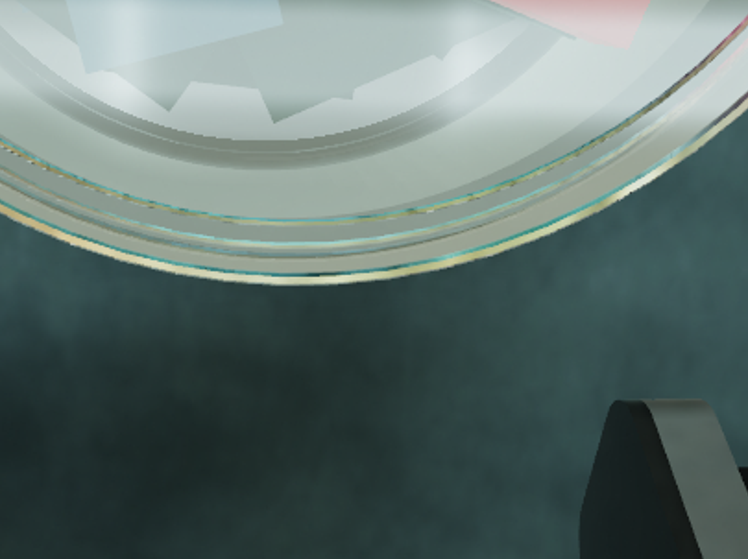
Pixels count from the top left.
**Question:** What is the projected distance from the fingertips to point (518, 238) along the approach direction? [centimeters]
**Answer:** Only counting the approach direction, point (518, 238) is forward of the fingertip plane by 0.8 cm.

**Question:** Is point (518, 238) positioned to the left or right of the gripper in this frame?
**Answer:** Relative to the gripper, point (518, 238) is on the right.

